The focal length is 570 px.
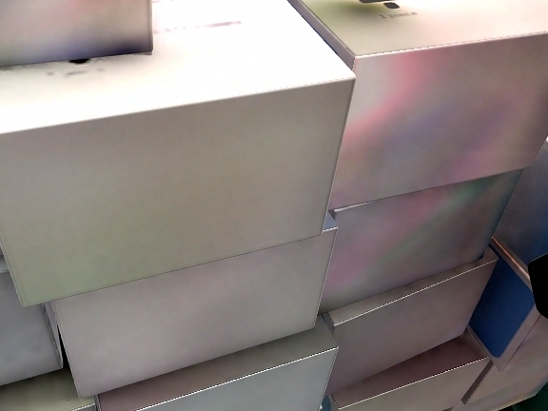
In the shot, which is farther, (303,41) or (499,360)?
(499,360)

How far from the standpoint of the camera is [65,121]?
8.4cm

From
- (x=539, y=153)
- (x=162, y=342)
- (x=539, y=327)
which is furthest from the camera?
(x=539, y=327)

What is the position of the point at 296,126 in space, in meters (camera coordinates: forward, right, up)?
(0.103, 0.004, 0.014)

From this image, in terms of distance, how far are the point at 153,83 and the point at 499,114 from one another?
0.082 metres

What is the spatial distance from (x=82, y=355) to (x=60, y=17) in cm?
7.3

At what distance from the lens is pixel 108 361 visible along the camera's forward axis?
13.2cm

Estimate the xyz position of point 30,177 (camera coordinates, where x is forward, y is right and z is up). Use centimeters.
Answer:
(8.8, -3.8, 0.4)

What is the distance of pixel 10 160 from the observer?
8.5 centimetres

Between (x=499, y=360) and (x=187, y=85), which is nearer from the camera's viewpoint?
(x=187, y=85)

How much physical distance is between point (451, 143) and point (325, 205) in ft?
0.116

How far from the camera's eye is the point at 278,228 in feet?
0.397

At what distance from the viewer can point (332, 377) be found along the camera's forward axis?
18.2cm

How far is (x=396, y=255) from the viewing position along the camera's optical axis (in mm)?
161

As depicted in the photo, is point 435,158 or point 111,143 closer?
point 111,143

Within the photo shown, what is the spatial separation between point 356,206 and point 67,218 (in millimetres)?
69

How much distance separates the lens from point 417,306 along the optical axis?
180 mm

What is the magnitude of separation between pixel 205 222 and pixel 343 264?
53mm

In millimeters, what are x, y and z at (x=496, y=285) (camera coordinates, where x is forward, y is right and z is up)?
(196, 75, -27)

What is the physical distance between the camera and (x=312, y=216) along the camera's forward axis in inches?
4.83

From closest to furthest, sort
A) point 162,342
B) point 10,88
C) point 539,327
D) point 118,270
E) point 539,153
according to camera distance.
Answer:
1. point 10,88
2. point 118,270
3. point 162,342
4. point 539,153
5. point 539,327

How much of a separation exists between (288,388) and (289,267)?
0.151ft

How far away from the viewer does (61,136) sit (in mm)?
86
